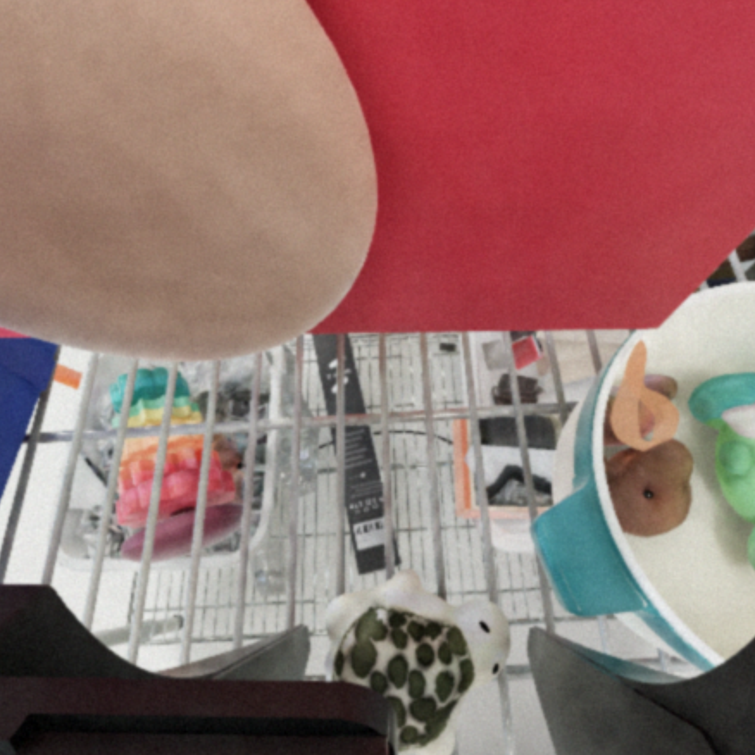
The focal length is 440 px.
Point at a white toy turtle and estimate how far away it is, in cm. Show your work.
Pixel: (376, 630)
Endpoints: (324, 613), (465, 698)
Size in pixels = sqrt((465 - 324)**2 + (698 - 613)**2) = 165 px
True size ~ 5.4 cm
Distance = focal length * true size / size in pixels = 440 * 5.4 / 165 = 14.4 cm
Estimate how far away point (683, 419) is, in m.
0.19
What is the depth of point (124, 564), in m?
0.61
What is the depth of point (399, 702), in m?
0.13
